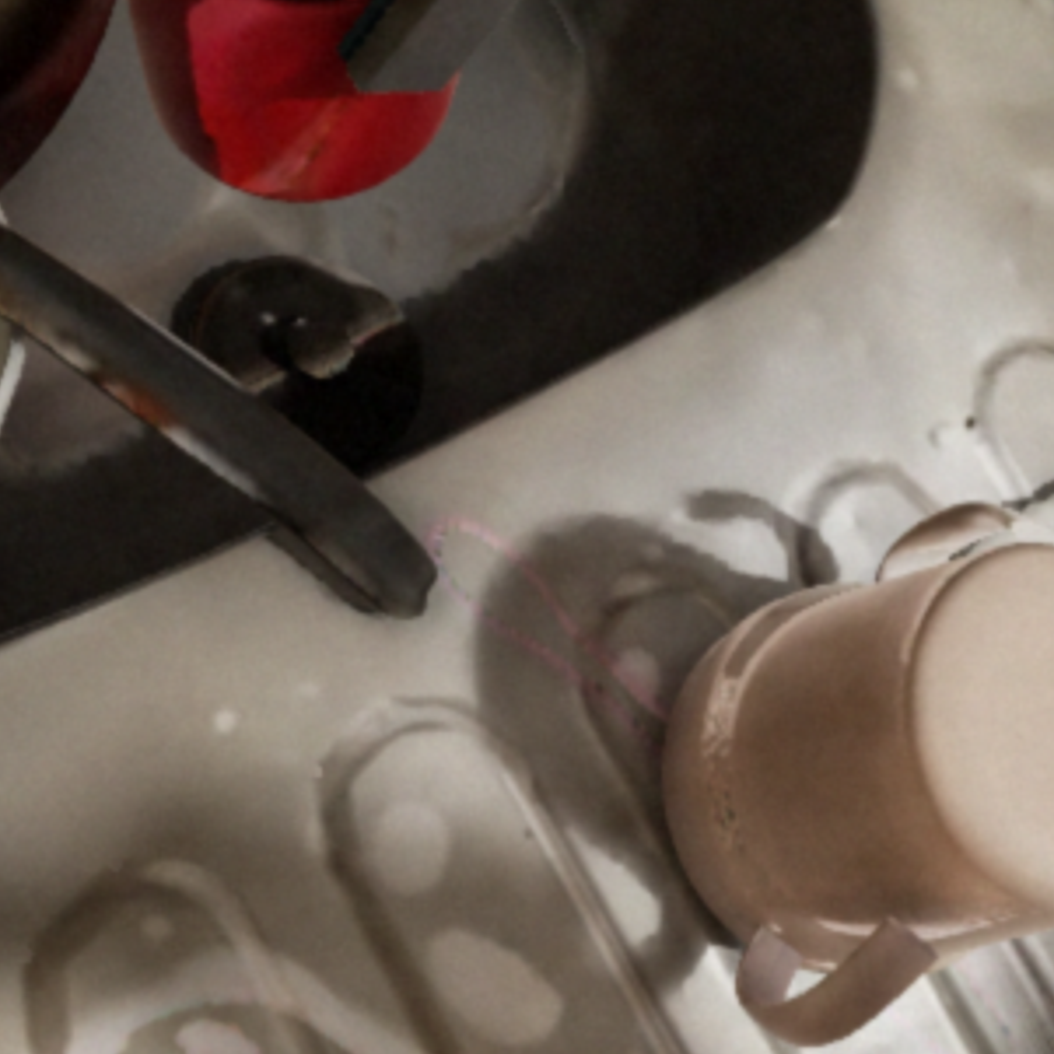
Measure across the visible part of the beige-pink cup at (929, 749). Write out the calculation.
Physical size ≈ 7.3 cm
Opposite edges: (854, 581), (1013, 937)
Size in pixels = √((1013 − 854)² + (937 − 581)²) = 390 px
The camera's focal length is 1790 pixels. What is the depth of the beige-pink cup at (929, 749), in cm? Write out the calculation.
Depth = focal length × physical size ÷ size in pixels = 1790 × 7.3 ÷ 390 = 33.5 cm
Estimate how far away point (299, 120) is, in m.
0.325
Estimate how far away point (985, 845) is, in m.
0.303
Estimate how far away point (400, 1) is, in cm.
29.0
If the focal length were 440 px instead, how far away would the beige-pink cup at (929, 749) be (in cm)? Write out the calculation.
Depth = focal length × physical size ÷ size in pixels = 440 × 7.3 ÷ 390 = 8.2 cm
